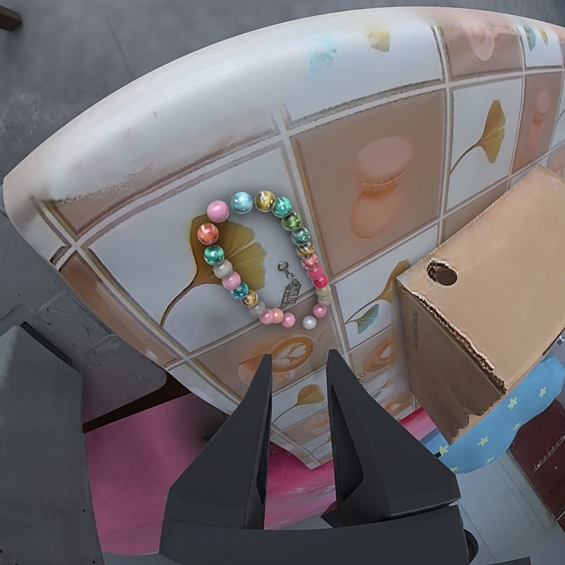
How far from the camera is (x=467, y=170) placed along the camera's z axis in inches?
6.79

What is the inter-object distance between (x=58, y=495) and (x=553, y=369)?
135.9cm

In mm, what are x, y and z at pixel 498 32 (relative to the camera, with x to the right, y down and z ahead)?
(143, -165, 105)

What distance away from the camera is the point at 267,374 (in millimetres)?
105

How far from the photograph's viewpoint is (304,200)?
138mm

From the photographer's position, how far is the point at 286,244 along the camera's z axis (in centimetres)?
15.1

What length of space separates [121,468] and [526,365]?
0.762 metres

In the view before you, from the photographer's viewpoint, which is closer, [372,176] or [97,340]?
[372,176]

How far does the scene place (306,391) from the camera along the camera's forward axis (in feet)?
0.905

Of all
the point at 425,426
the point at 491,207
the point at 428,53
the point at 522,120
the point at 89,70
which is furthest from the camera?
the point at 425,426

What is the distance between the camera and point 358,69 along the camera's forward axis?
0.102m

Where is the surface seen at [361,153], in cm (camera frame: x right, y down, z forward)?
(3.9, -6.4, 13.2)

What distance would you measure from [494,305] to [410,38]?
17.3 centimetres

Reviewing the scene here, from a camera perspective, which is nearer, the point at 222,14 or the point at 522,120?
the point at 522,120

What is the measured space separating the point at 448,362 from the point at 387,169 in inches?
5.98

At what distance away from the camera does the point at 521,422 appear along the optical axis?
0.715 m

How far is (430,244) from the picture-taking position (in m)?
0.208
